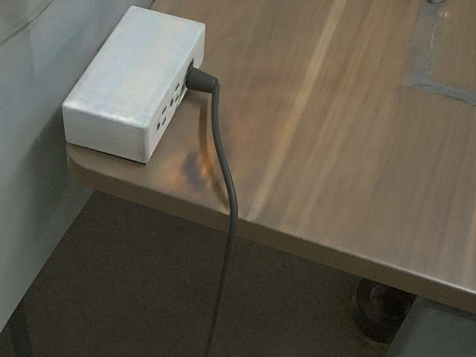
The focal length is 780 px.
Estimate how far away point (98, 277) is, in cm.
157.8
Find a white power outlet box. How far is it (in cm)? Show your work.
Position in the image: (105, 122)
Edge pixels: (93, 59), (178, 105)
Apparent size = sqrt((178 - 93)**2 + (105 - 59)**2) = 97 px
Real size ~ 8.1 cm
Depth = focal length * real size / apparent size = 780 * 8.1 / 97 = 65.1 cm
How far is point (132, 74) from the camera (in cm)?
63.6
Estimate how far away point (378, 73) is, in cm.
74.3
